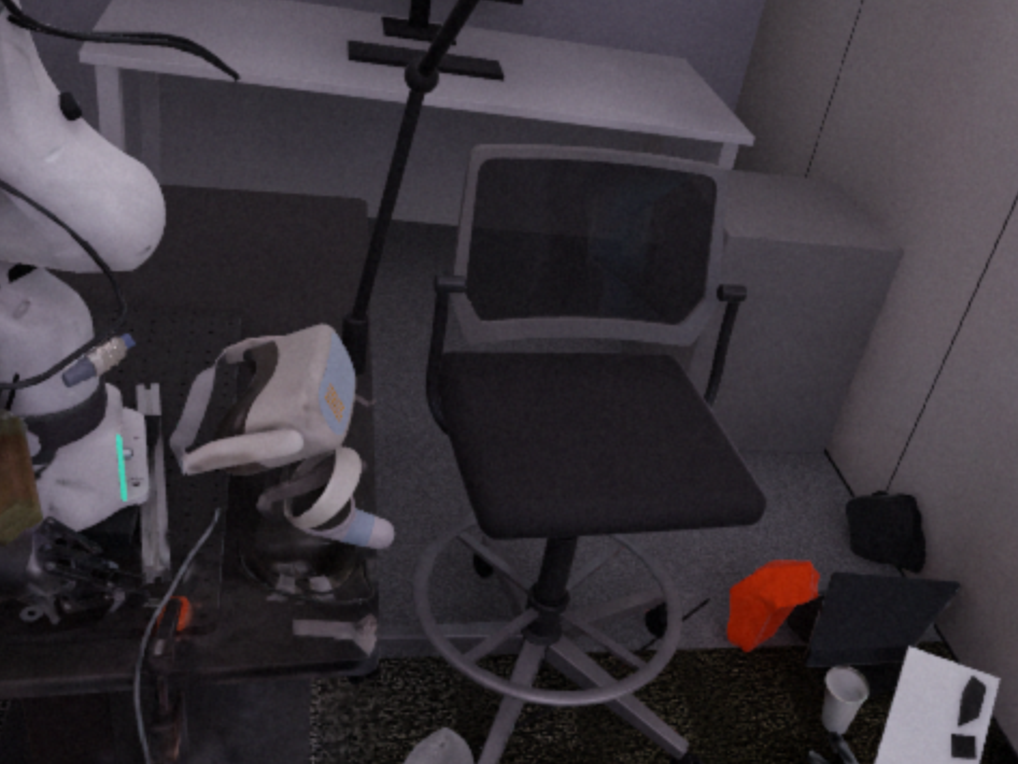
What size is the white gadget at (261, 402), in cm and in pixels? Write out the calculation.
Actual size ≈ 18.6 cm
Opposite edges: (176, 427), (354, 376)
Apparent size = sqrt((354 - 176)^2 + (427 - 376)^2) = 185 px
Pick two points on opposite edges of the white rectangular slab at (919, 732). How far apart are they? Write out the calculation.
Actual size ≈ 18.4 cm
Opposite edges: (885, 723), (981, 751)
Apparent size = sqrt((981 - 885)^2 + (751 - 723)^2) = 100 px
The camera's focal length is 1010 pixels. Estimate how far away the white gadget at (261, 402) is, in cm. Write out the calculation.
Depth = focal length * actual size / apparent size = 1010 * 18.6 / 185 = 101.5 cm
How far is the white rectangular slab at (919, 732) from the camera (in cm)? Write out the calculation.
Depth = focal length * actual size / apparent size = 1010 * 18.4 / 100 = 185.8 cm
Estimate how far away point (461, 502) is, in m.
2.506
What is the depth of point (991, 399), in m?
2.311
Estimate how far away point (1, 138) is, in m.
0.764
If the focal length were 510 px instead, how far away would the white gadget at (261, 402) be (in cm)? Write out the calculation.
Depth = focal length * actual size / apparent size = 510 * 18.6 / 185 = 51.3 cm
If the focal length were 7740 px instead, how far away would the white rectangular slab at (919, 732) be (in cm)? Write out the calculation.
Depth = focal length * actual size / apparent size = 7740 * 18.4 / 100 = 1424.2 cm
